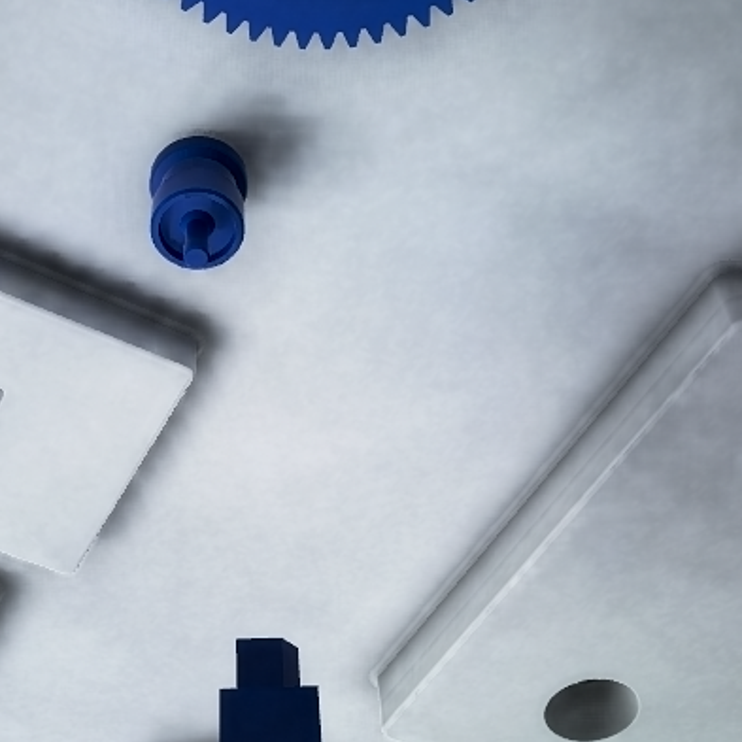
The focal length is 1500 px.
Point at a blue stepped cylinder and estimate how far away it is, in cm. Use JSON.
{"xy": [187, 238], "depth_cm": 20.4}
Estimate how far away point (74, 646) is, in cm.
28.1
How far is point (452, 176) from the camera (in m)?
0.219
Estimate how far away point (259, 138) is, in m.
0.215
